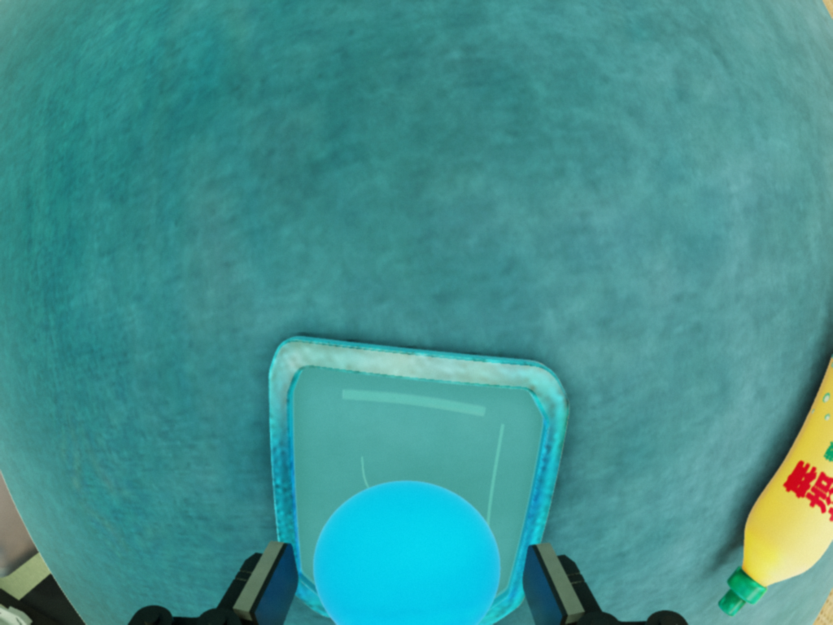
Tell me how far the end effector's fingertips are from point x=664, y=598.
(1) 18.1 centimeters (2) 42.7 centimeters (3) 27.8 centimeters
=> (1)
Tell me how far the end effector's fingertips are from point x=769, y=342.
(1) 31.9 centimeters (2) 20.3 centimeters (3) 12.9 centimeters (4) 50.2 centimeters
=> (2)
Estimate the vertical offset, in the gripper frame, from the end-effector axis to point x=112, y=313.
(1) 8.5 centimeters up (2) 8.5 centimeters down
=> (1)
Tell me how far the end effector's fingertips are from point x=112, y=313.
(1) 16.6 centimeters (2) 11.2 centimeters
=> (1)
